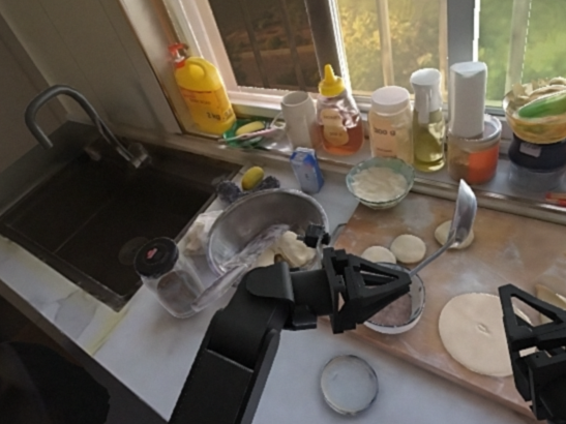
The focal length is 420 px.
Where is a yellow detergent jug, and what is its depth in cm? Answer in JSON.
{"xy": [203, 84], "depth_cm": 108.7}
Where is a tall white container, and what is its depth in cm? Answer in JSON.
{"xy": [474, 102], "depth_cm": 70.3}
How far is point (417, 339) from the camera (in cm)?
63.1
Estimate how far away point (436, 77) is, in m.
0.740
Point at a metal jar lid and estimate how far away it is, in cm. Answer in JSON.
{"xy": [341, 380], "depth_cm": 64.0}
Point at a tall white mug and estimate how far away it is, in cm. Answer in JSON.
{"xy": [300, 112], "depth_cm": 95.2}
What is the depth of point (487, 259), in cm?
69.2
